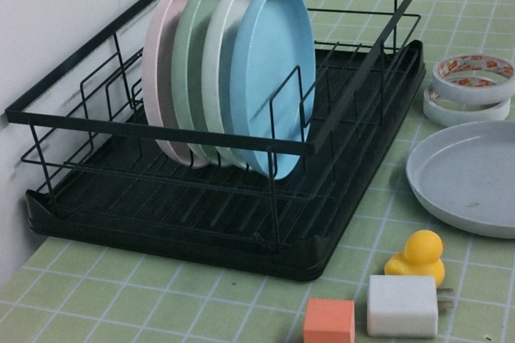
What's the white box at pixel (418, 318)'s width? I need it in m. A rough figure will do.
about 0.05 m

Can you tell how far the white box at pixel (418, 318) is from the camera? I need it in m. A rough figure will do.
about 0.67 m

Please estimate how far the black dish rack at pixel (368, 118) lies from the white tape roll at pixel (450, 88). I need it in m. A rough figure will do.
about 0.11 m

